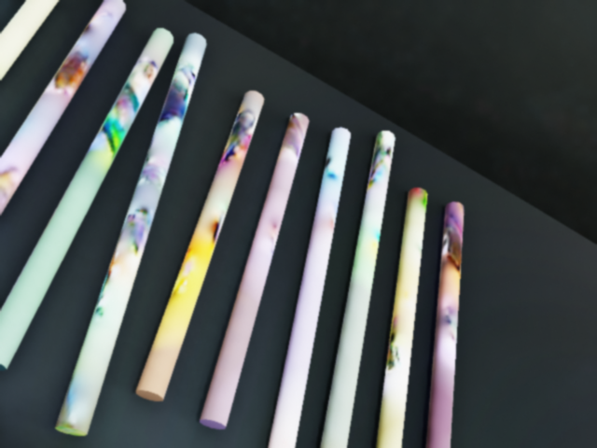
What distance separates the pencil at pixel column 36, row 285 from the camera (millimeters)? 152 mm
Find the distance between point column 504, row 141 and the camera. (Unit: millimeters) 269 mm
Compute the depth of point column 306, row 385 in camera coordinates. (Unit: millimeters) 186 mm
Compare the depth of point column 290, row 194 and point column 198, row 302; which is closer to the camera? point column 198, row 302
Depth of point column 485, row 133 minus depth of point column 70, row 40 (millimeters)? 68 mm
